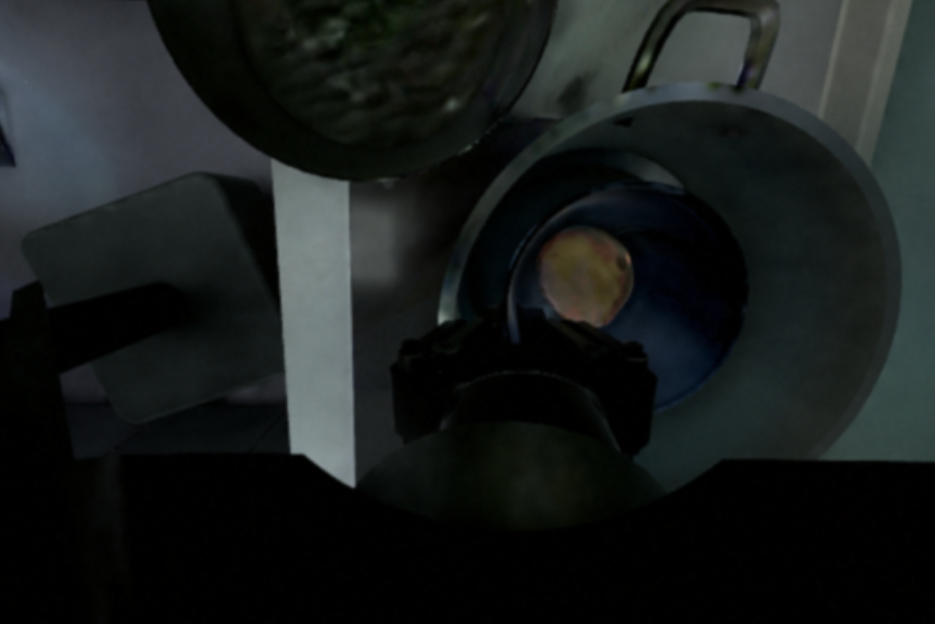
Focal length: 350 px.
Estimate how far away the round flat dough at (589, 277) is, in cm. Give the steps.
Actual span ≈ 8.8 cm
Endpoints: (550, 239), (620, 308)
Apparent span = √((620 − 550)² + (308 − 239)²) = 98 px
Distance from the camera = focal length × actual span ÷ apparent span = 350 × 8.8 ÷ 98 = 31.4 cm
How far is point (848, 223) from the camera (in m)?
0.194
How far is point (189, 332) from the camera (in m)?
0.967
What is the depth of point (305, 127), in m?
0.340
